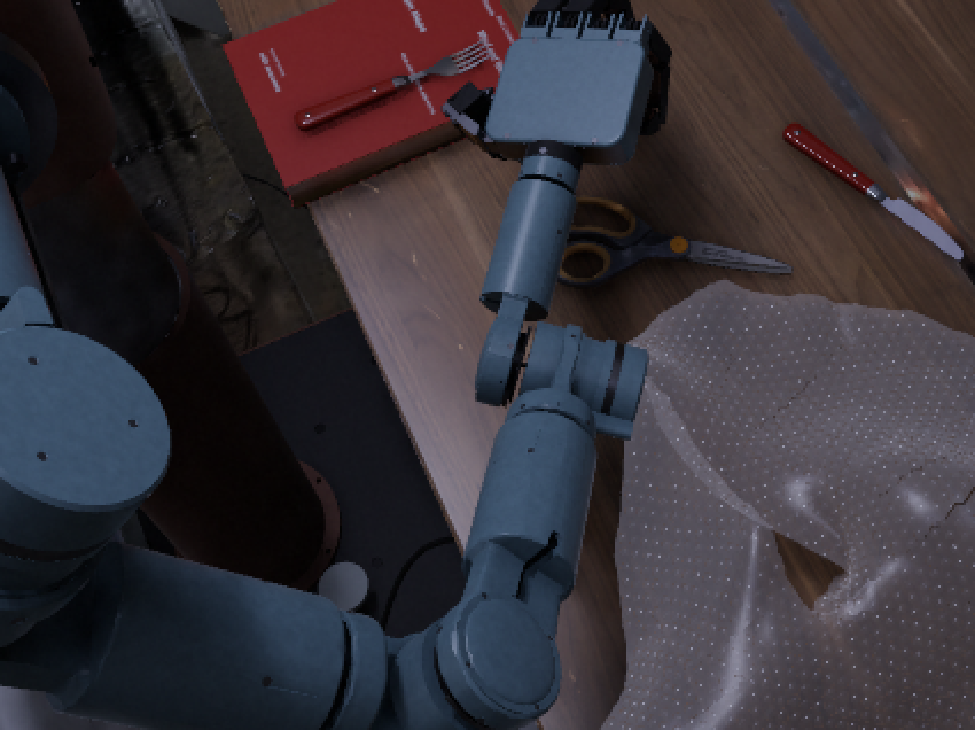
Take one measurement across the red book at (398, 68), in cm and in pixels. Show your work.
Physical size: about 23.5 cm
Opposite edges: (259, 126), (511, 22)
Size in pixels = sqrt((511 - 259)^2 + (126 - 22)^2) = 273 px
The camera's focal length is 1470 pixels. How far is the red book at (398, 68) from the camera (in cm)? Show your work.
Distance from the camera = focal length * physical size / size in pixels = 1470 * 23.5 / 273 = 126.5 cm
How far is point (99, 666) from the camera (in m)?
0.67
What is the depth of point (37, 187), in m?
0.91
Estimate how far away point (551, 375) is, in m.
0.96
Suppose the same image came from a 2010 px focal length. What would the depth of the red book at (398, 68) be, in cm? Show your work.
Distance from the camera = focal length * physical size / size in pixels = 2010 * 23.5 / 273 = 173.0 cm
